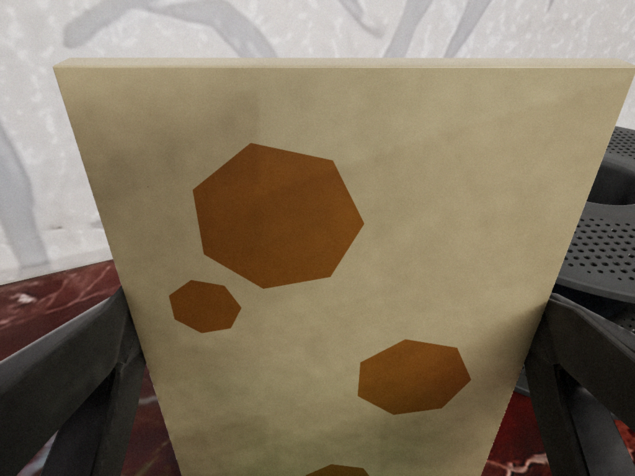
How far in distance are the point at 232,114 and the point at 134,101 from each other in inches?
0.52

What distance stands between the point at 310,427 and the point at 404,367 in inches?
1.10

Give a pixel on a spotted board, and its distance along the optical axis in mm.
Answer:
[380,230], 72 mm

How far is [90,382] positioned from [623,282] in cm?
17.6

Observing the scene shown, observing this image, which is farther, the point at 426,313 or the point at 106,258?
the point at 106,258

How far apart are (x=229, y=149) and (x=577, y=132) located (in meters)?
0.049

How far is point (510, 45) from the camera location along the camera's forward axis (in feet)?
1.302

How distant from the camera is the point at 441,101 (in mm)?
60

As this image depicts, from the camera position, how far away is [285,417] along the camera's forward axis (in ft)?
0.325

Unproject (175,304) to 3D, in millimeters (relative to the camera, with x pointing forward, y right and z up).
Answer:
(80, -26, -12)

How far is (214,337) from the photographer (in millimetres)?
85

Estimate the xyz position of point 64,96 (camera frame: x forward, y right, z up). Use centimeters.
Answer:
(6.0, -3.4, 1.9)

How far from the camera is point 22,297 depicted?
254mm

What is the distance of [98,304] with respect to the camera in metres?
0.078

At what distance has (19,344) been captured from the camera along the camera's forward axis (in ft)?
0.738

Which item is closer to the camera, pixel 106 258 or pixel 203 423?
pixel 203 423

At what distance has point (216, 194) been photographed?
68 mm

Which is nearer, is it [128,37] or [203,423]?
[203,423]
